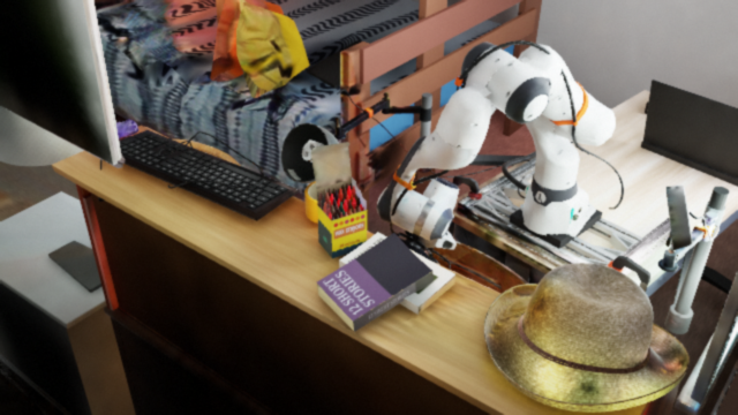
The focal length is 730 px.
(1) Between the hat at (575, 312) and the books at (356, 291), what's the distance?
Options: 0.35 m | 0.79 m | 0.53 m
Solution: 0.35 m
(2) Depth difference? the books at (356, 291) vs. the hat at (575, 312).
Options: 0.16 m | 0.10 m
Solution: 0.16 m
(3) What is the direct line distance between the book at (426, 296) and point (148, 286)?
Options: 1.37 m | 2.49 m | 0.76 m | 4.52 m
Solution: 0.76 m
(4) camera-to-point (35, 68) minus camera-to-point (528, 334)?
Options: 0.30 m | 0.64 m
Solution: 0.30 m
